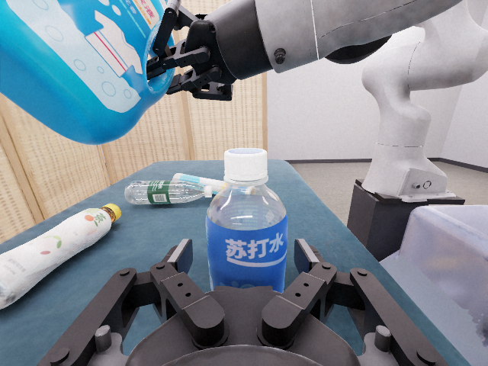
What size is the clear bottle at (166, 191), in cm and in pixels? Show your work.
True size ≈ 20.5 cm
Endpoints: (124, 192), (204, 191)
Size in pixels = √((204 - 124)² + (192 - 191)²) = 80 px
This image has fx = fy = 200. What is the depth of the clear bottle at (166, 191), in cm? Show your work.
Depth = focal length · true size / size in pixels = 200 · 20.5 / 80 = 51.2 cm
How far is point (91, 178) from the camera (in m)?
1.046
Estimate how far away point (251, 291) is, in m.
0.101
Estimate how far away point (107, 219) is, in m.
0.397
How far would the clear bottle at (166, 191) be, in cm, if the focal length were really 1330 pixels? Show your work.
Depth = focal length · true size / size in pixels = 1330 · 20.5 / 80 = 340.8 cm
